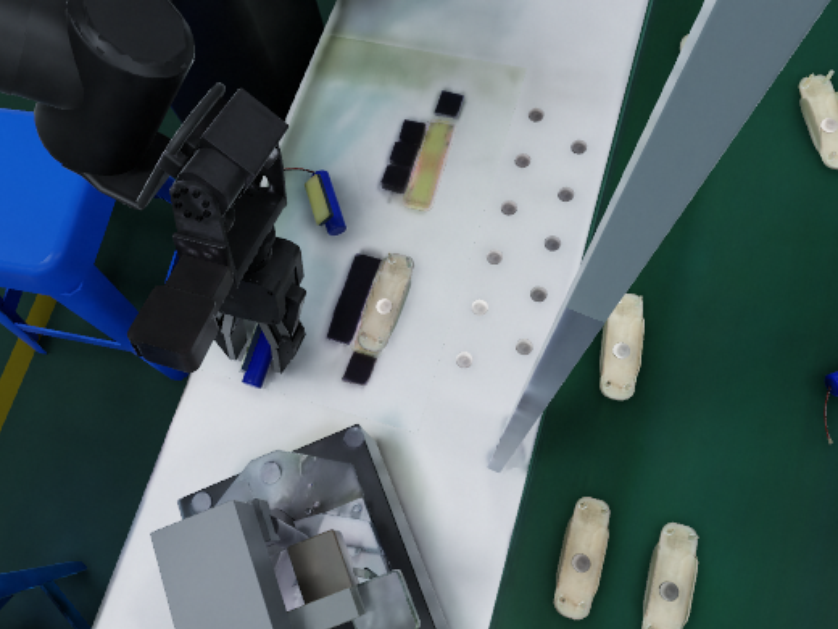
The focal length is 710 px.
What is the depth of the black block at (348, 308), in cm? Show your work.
True size: about 8.8 cm
Edges: (338, 341), (367, 256)
Size in the image = sqrt((367 - 338)^2 + (341 - 256)^2) = 90 px
Distance from the camera = focal length * true size / size in the image = 710 * 8.8 / 90 = 69.4 cm
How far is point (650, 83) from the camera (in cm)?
70.0
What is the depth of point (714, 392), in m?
0.61
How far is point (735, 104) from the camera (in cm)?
10.7
